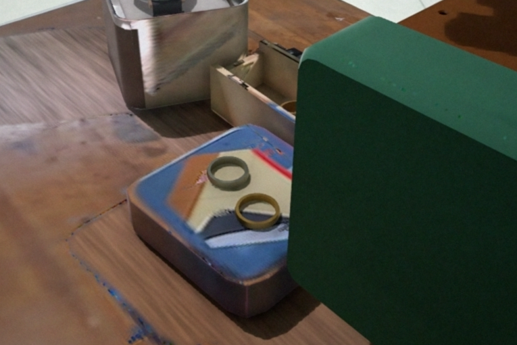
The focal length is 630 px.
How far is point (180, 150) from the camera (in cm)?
37.9
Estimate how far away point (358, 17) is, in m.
0.521
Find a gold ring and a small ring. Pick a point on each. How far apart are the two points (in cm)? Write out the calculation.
Gold ring: at (265, 225), depth ~ 29.3 cm
Small ring: at (244, 166), depth ~ 32.7 cm
Difference in the image plane ~ 2.5 cm
Depth difference = 32.7 - 29.3 = 3.4 cm
Straight-line distance = sqrt(difference in the image plane**2 + depth difference**2) = sqrt(2.5**2 + 3.4**2) = 4.2 cm
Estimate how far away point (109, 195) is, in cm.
34.8
